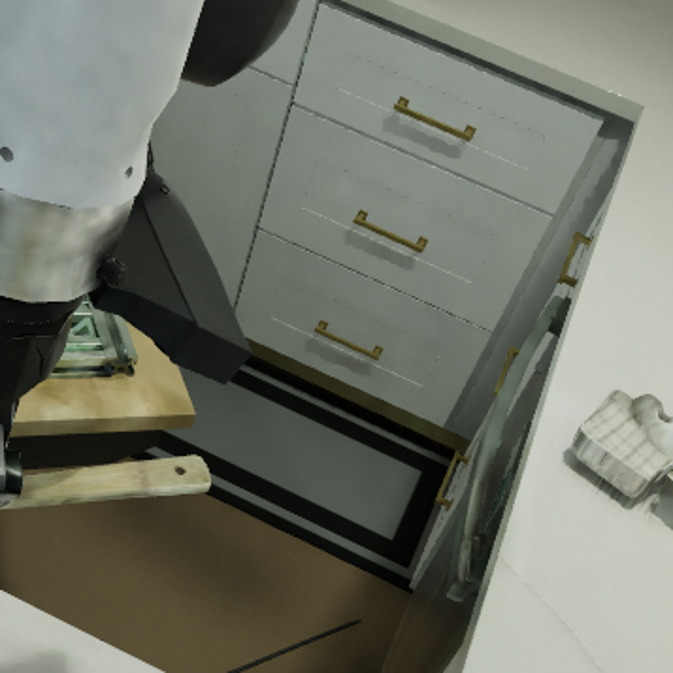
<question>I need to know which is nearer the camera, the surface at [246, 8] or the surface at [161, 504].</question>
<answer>It's the surface at [246, 8].</answer>
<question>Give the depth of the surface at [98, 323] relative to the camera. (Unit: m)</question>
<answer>Roughly 1.21 m from the viewpoint.</answer>
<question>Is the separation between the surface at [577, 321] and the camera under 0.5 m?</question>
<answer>Nope.</answer>
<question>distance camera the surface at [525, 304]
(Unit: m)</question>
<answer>Looks like 2.02 m.</answer>
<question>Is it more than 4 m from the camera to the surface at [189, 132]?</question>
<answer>Nope.</answer>
